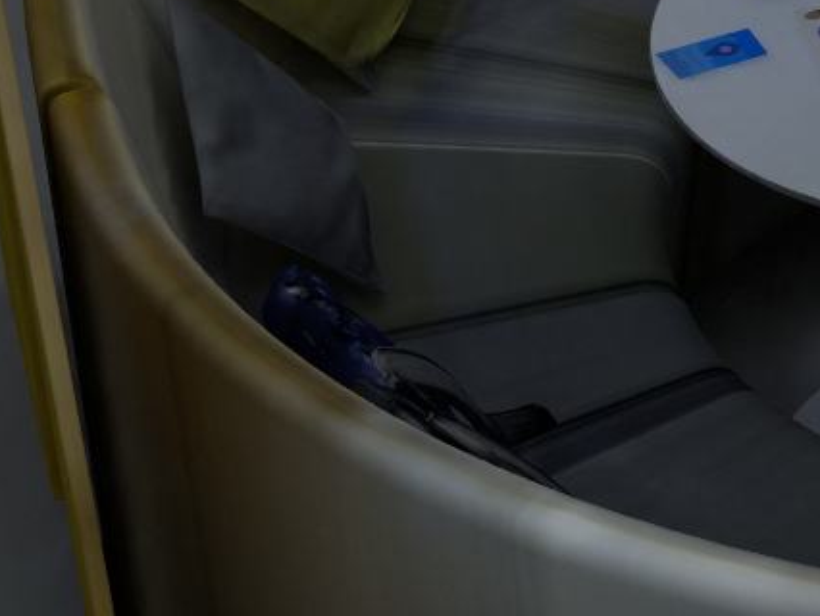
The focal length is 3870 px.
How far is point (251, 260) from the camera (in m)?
4.859
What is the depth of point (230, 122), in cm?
468.7
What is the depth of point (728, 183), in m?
5.274
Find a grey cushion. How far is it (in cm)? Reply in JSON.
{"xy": [274, 176], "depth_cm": 466.7}
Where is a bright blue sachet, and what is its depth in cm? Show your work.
Position in the image: (736, 45)
Edge pixels: (668, 66), (758, 40)
Apparent span = √((758 − 668)² + (66 − 40)²) = 94 px
True span ≈ 11.9 cm
Distance = focal length × true span ÷ apparent span = 3870 × 11.9 ÷ 94 = 489.9 cm
